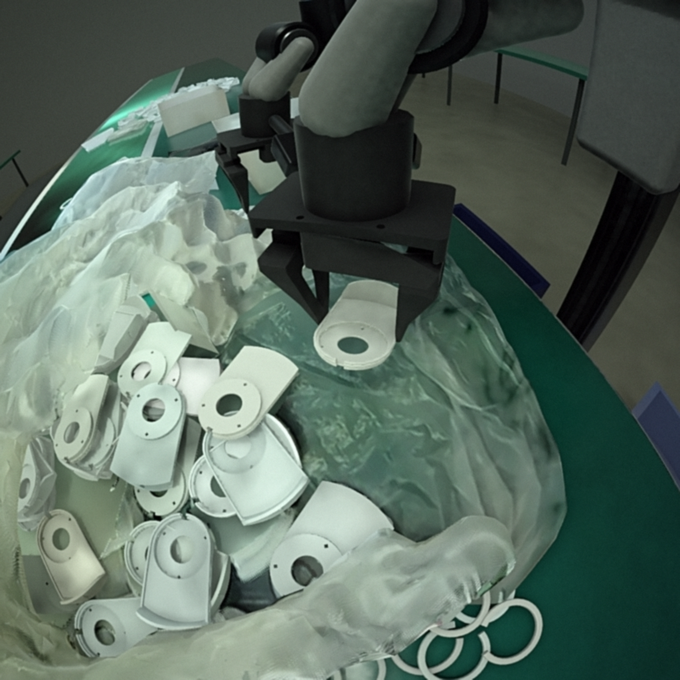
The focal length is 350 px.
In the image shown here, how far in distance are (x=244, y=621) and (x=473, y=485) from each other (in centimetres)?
16.8

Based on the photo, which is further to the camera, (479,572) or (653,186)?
(653,186)

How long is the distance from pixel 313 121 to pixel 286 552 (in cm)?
24.3

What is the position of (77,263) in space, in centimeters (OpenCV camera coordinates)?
(-25.9, -7.6, 27.3)

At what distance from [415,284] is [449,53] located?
0.343ft

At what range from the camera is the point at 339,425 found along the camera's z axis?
0.26 m

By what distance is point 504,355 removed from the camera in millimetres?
263

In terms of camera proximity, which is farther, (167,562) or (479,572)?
(167,562)

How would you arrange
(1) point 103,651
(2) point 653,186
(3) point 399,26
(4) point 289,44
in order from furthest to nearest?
(2) point 653,186 → (4) point 289,44 → (1) point 103,651 → (3) point 399,26

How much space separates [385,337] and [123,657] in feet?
0.88

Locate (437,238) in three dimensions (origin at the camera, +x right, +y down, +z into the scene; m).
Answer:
(0.042, -0.044, 0.144)

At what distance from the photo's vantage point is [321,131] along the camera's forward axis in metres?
0.12

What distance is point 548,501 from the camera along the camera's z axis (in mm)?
192

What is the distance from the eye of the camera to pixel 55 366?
20.6 cm

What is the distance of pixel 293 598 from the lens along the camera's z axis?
0.16 m

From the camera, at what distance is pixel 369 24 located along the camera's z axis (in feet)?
0.26

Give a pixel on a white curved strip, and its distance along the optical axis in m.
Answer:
(481,661), 0.142 m

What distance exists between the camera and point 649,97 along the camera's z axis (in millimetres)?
235

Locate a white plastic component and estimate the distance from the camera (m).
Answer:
(362,311), 0.269 m
